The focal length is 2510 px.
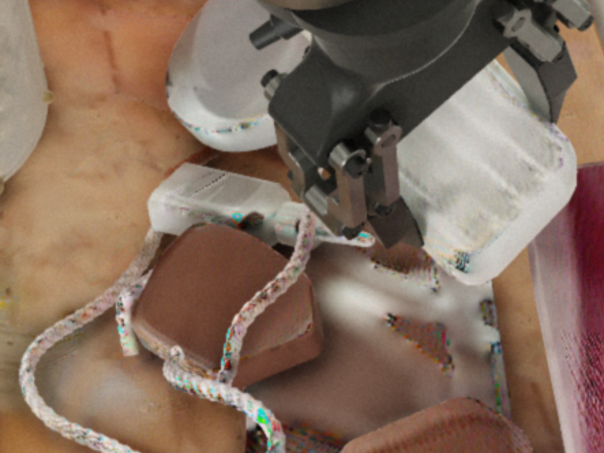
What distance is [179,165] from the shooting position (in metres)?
1.032

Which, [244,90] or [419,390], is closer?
[419,390]

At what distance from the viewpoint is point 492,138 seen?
83.6cm

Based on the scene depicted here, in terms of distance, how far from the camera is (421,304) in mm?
965

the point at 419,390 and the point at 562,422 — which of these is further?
the point at 419,390

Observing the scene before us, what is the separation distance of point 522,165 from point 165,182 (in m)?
0.215

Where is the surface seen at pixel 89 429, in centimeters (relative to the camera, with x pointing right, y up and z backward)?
(-7.9, -7.5, -93.7)

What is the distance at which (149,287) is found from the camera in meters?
0.964

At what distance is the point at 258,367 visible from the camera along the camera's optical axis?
0.933 m

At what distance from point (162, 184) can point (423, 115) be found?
263 mm

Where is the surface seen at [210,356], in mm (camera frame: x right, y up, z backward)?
(-34, -48, -932)

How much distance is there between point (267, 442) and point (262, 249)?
105mm

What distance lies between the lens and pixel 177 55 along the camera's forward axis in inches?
41.85

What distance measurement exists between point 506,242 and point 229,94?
0.725 feet

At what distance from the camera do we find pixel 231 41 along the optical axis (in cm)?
104.5

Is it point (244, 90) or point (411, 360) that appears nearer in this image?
point (411, 360)

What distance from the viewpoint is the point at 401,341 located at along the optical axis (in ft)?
3.124
